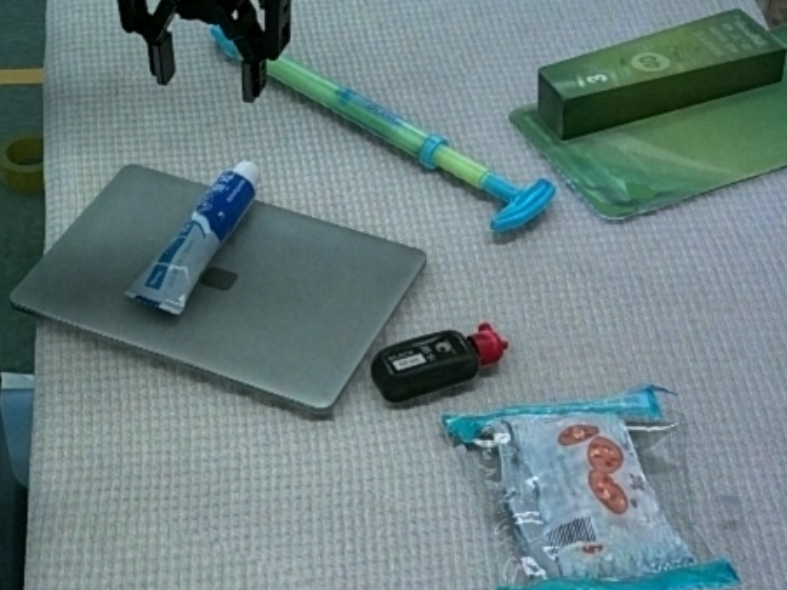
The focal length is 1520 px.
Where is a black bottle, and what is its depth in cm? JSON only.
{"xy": [418, 364], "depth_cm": 121.8}
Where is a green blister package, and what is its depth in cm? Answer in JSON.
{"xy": [730, 113], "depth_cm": 146.0}
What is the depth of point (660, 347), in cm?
126.1
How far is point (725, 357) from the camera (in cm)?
125.1
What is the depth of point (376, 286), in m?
1.30
